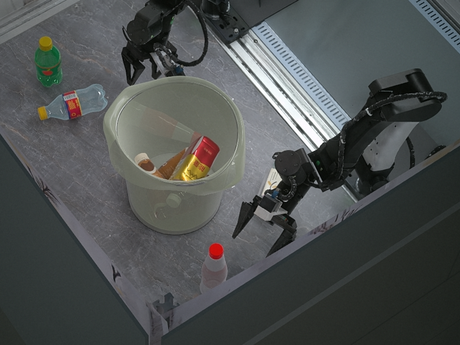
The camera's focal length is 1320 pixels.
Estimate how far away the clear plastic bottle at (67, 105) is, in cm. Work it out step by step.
Actual span ≈ 14.2 cm
Opposite edges: (46, 111), (105, 95)
Span in the image = √((105 - 46)² + (111 - 95)²) = 61 px
Depth = focal length · actual span / span in the image = 1320 · 14.2 / 61 = 307.3 cm
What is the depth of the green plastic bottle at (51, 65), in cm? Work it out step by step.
Actual span ≈ 6.1 cm
Opposite edges: (35, 67), (61, 64)
Span in the image = √((61 - 35)² + (67 - 64)²) = 26 px
Depth = focal length · actual span / span in the image = 1320 · 6.1 / 26 = 309.7 cm
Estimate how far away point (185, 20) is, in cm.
325.7
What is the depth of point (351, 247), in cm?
203.1
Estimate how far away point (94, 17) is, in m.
3.259
